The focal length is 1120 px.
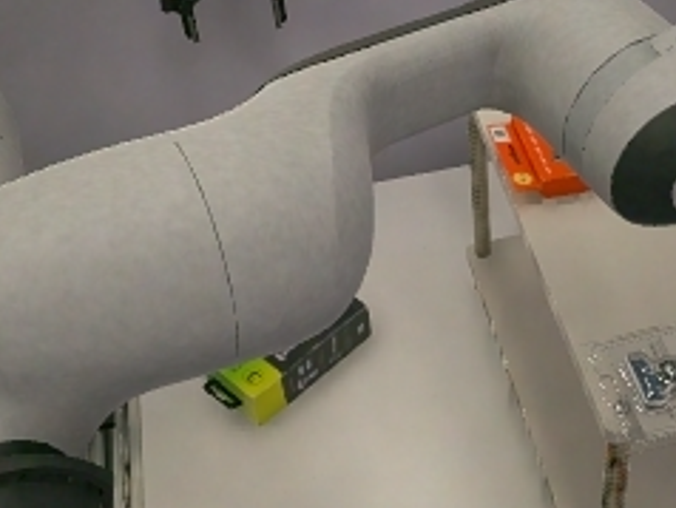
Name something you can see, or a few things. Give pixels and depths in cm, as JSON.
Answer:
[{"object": "razor blister pack", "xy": [663, 390], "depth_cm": 79.1}]

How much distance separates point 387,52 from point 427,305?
2.775 ft

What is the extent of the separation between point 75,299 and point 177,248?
0.144 feet

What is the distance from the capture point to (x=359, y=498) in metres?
1.23

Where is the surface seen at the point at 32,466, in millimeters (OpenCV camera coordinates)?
(-120, 84, 459)

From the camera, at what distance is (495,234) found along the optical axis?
58.55 inches

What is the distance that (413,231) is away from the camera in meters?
1.51

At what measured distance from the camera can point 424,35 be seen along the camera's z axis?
60.3 cm

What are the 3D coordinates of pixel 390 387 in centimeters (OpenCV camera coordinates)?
(6.3, 15.9, 133.0)

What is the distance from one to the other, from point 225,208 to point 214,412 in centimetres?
89.7

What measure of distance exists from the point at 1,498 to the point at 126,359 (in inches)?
2.79

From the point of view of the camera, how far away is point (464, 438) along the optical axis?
126.5cm

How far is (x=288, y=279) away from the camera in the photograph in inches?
18.86

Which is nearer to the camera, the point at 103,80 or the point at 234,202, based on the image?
the point at 234,202

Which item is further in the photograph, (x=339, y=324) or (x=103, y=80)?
(x=103, y=80)

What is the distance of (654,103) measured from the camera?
54.7 cm

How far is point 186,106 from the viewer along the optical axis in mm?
1495
